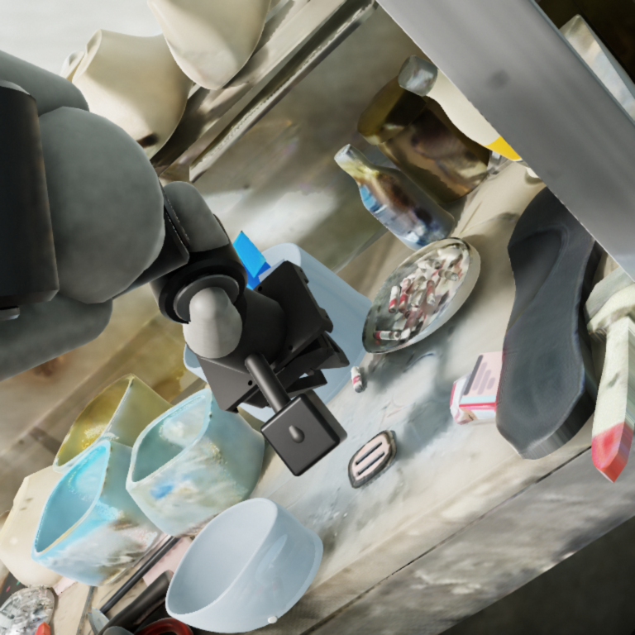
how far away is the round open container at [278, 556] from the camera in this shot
It's about 0.656 metres away.

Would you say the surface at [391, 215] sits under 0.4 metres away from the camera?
Nope.

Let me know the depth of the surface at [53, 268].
About 0.284 metres.

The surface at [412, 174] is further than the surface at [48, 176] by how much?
by 0.559 metres

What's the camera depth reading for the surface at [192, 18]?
Around 0.625 metres.

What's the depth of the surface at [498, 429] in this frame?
Roughly 0.606 metres from the viewpoint.

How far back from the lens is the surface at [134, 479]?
Depth: 0.833 metres.

